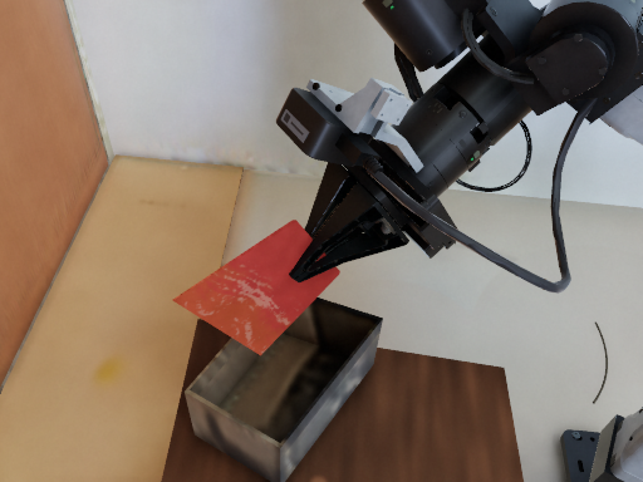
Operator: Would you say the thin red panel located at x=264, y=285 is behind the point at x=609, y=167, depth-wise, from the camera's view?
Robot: no
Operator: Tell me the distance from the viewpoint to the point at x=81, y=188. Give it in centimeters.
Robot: about 96.6 cm
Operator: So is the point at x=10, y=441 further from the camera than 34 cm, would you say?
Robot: yes
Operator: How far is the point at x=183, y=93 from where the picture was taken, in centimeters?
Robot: about 96.8 cm
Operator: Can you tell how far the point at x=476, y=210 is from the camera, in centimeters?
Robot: about 103.1 cm
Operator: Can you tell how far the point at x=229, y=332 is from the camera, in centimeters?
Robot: about 42.9 cm
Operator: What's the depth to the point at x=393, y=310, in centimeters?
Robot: about 89.0 cm
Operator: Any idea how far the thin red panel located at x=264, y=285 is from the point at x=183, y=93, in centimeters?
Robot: about 63.4 cm
